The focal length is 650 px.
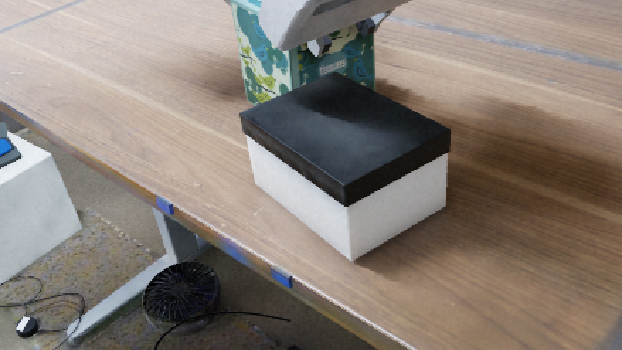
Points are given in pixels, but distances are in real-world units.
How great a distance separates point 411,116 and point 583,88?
10.94 inches

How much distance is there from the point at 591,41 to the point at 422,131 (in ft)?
1.316

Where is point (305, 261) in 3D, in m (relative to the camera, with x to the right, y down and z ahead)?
(-0.005, 0.074, 0.550)

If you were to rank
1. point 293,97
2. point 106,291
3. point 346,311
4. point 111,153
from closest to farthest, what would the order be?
point 346,311 < point 293,97 < point 111,153 < point 106,291

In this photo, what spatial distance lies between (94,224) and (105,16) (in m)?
1.130

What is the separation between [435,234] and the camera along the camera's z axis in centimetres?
56.1

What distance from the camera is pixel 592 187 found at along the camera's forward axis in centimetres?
59.1

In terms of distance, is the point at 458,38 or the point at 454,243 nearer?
the point at 454,243

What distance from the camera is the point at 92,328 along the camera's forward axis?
5.463ft

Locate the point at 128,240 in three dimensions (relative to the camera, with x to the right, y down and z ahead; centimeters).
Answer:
(-56.7, 20.2, 199.6)

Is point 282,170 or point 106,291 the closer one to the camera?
point 282,170

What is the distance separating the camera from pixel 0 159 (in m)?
1.886

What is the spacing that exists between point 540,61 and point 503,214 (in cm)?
30.3

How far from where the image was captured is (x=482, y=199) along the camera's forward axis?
0.594 meters

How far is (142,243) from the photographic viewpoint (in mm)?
1977

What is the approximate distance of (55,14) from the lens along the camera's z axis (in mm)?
1130

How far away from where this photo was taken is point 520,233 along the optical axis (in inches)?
21.71
